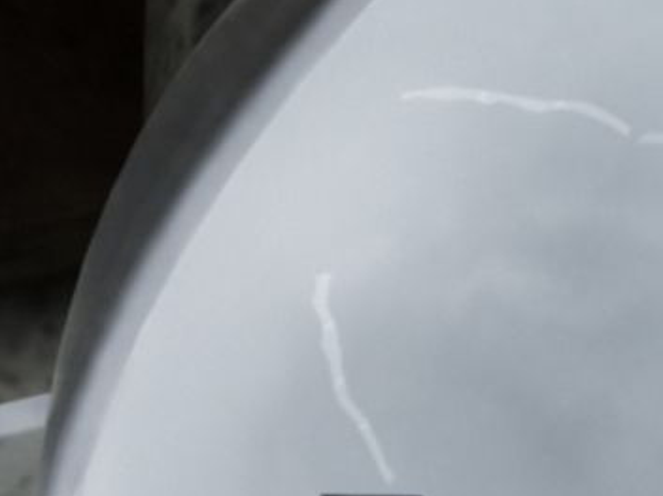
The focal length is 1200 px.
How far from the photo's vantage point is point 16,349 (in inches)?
5.82

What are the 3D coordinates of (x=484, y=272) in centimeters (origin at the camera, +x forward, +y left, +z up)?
(16.7, -2.0, -0.4)

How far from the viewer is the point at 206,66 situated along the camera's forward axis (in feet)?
0.28

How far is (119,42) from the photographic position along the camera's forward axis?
0.27 metres

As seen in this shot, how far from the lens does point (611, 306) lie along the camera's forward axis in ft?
0.55

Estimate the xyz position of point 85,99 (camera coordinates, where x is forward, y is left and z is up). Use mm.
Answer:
(272, 56, 34)

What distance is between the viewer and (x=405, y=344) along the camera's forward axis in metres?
0.17

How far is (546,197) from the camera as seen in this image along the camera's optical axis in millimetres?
165

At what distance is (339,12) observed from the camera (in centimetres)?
7.2

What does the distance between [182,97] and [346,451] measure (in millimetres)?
84

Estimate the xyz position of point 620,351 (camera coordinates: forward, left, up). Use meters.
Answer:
(0.169, -0.038, -0.014)

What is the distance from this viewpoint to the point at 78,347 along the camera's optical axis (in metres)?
0.08

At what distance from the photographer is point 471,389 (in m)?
0.17

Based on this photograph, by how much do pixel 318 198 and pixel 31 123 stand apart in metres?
0.13
